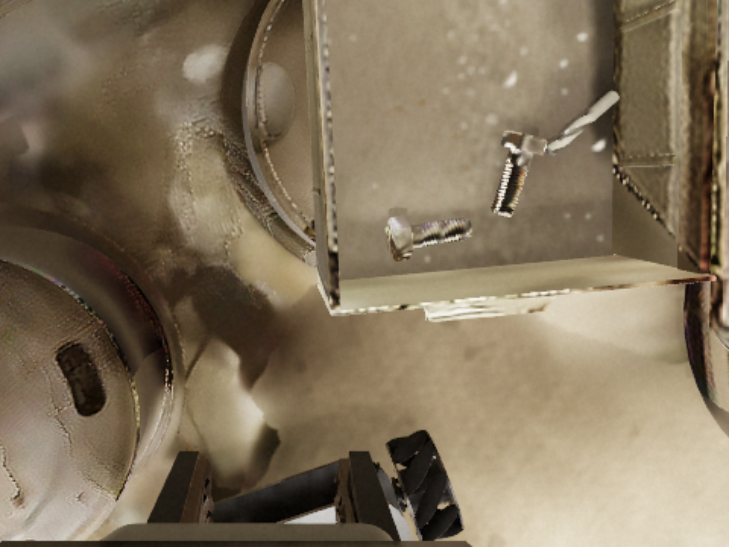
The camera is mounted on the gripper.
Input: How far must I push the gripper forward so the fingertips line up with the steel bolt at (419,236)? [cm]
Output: Approx. 14.7 centimeters
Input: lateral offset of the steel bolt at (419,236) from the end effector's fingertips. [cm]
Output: Right by 5.6 centimeters
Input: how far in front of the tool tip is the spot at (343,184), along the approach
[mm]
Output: Approx. 161 millimeters
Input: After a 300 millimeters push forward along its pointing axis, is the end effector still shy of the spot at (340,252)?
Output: No
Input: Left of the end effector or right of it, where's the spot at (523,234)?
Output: Right
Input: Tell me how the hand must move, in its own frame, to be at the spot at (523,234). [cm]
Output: Right by 10.3 centimeters / up by 2.9 centimeters / forward by 16.1 centimeters
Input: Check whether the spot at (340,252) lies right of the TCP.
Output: Yes
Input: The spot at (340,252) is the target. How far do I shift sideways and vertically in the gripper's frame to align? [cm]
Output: Right by 2.5 centimeters / up by 2.2 centimeters
